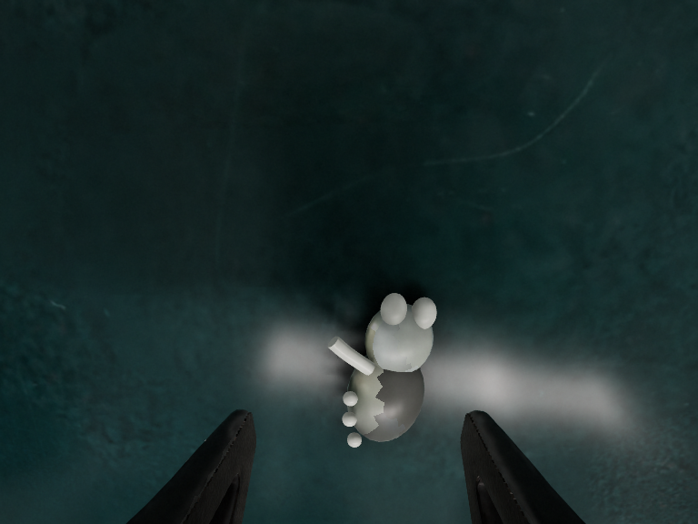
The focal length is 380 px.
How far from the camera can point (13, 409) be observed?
6.19 inches

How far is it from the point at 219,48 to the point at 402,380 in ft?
0.404

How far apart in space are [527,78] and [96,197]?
14.7 centimetres

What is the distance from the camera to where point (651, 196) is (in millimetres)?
125

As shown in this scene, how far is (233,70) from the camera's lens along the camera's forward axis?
12.1cm

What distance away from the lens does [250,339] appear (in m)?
0.145

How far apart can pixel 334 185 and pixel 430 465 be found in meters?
0.118

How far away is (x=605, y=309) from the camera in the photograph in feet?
0.445

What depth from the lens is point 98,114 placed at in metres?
0.126

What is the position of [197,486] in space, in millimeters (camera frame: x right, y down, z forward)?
(-28, 41, 70)

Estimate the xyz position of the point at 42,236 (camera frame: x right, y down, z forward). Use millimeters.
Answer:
(-110, -9, 138)

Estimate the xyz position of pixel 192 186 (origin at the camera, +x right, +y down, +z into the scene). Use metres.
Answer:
(-0.053, -0.026, 0.131)

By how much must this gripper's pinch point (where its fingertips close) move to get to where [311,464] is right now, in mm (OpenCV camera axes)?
(-18, 42, 59)

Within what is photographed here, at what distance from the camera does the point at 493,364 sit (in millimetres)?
143

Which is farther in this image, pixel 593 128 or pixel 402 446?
pixel 402 446

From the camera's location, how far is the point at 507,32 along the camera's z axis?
115 millimetres

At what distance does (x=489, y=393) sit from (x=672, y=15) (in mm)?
133

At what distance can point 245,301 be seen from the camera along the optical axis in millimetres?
141

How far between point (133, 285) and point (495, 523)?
0.134 m

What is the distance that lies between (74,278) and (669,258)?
0.210 meters

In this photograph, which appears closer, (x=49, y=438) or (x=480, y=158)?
(x=480, y=158)

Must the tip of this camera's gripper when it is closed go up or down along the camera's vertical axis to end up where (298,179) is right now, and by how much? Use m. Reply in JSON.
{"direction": "up", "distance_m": 0.069}

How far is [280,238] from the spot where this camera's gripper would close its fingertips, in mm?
66

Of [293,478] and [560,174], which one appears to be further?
[293,478]

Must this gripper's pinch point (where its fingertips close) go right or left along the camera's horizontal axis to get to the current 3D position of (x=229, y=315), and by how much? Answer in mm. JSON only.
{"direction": "left", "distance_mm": 47}
